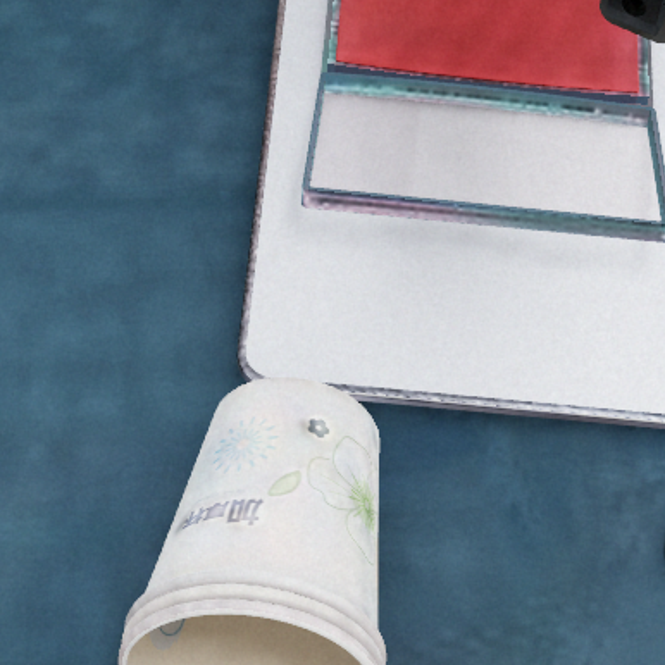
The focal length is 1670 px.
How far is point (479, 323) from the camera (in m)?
0.574
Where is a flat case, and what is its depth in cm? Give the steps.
Position in the image: (431, 87)
Opposite edges: (322, 65), (652, 97)
Apparent size = sqrt((652 - 322)^2 + (97 - 65)^2) = 332 px
True size ≈ 12.4 cm
Depth = focal length * true size / apparent size = 1670 * 12.4 / 332 = 62.4 cm
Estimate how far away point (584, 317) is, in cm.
58.2
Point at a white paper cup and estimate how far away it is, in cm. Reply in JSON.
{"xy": [285, 469], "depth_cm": 47.0}
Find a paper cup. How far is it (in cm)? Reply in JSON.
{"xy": [245, 641], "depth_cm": 50.3}
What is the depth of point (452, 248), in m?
0.590
